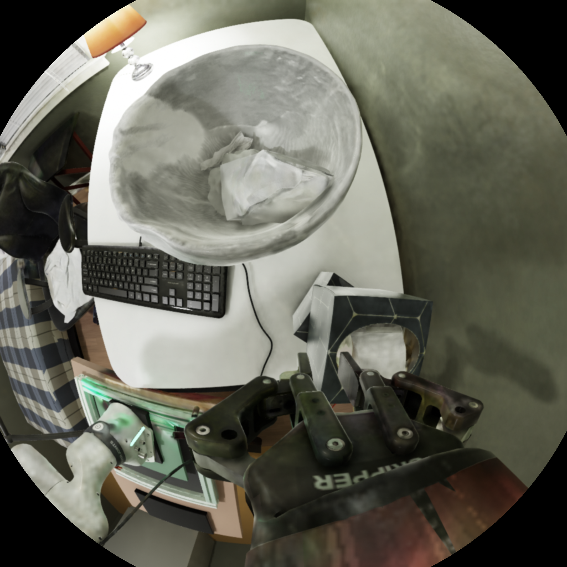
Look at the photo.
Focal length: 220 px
[request] Quick check: the black keyboard at <154, 274> or the tissue at <218, 155>, which is closer to the claw?
[reply] the tissue
[request] How far forward must the end effector still travel before its fingertips draw even with the used tissues at <237, 197>?
[reply] approximately 8.8 cm
[request] how far is the surface at <157, 85> in front of gripper along the direction its pointing
[reply] approximately 2.8 cm
[request] How far forward is the surface at <336, 201>, measured from the fingertips along where the gripper points?
[reply] approximately 2.1 cm
[request] How far does the arm still need to advance before the fingertips are even with the surface at <334, 180>?
[reply] approximately 4.4 cm
[request] Sideways and up-down adjustment to point the claw at the used tissues at <237, 197>?
[reply] left: 8.2 cm, up: 15.2 cm
[request] What's the planar correction from the current tool axis to the surface at <336, 201>?
[reply] right: 1.4 cm, up: 12.7 cm
[request] Tell me whether the hand should shift up or down, as the wrist camera sees it, to point at the surface at <157, 85>.
[reply] up
